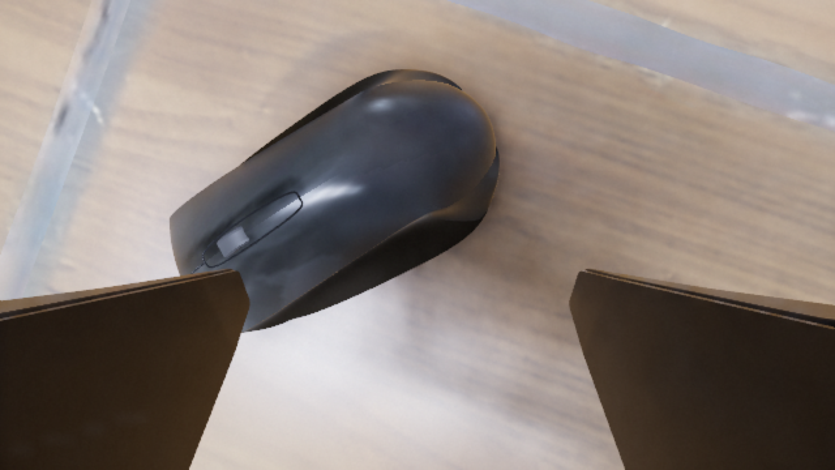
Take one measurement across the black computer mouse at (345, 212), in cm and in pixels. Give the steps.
Real size ~ 6.3 cm
Endpoints: (289, 128), (389, 279)
Size in the image = sqrt((389 - 289)**2 + (279 - 128)**2) = 181 px
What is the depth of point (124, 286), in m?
0.072
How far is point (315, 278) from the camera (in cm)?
15.4
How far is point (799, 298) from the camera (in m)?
0.174
